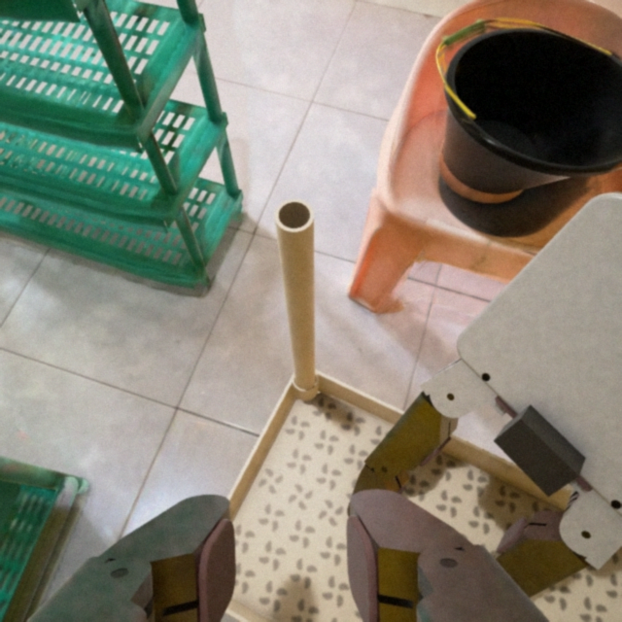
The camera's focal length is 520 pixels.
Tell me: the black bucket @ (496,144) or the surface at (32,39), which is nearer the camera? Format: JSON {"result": "black bucket @ (496,144)"}
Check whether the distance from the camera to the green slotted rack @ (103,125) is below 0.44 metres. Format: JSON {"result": false}
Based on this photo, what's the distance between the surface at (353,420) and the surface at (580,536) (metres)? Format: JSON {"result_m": 0.199}
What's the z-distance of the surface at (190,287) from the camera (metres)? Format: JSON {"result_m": 1.050}
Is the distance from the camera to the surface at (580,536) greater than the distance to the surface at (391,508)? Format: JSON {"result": true}
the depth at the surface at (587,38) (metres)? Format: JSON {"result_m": 0.795}
